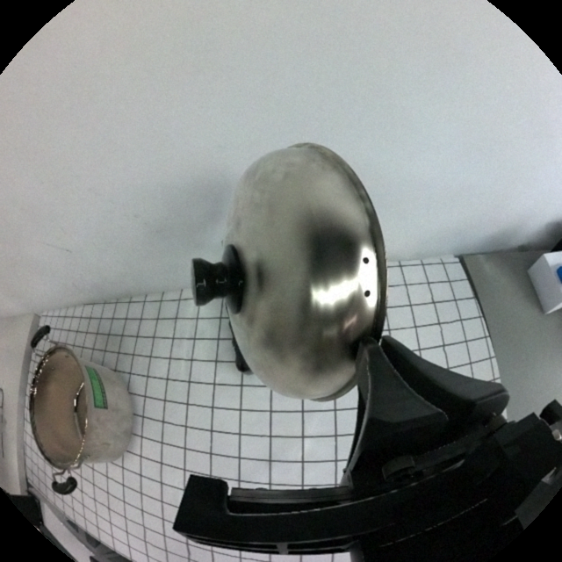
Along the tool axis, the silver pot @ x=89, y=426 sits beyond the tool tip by 3.8 centimeters.
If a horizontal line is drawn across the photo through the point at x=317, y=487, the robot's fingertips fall above it.
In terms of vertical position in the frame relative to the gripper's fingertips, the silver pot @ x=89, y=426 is further down.
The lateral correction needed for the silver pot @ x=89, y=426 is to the left.
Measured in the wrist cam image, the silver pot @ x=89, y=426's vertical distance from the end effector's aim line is 20.4 centimeters down.
